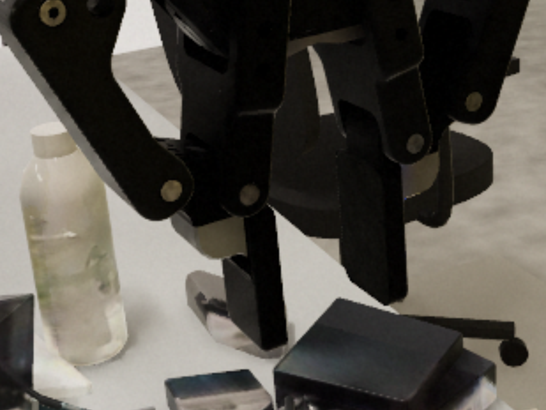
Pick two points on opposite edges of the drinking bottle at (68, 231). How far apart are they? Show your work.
Physical size ≈ 21.1 cm
Edges: (51, 122), (89, 365)
Size in the image = √((89 - 51)² + (365 - 122)²) = 246 px
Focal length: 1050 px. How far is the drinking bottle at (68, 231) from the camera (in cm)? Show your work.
Depth = focal length × physical size / size in the image = 1050 × 21.1 / 246 = 90.1 cm
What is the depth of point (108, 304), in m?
0.89
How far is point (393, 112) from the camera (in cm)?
24.7
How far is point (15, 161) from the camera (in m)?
1.44
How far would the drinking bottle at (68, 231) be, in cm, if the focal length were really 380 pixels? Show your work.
Depth = focal length × physical size / size in the image = 380 × 21.1 / 246 = 32.6 cm
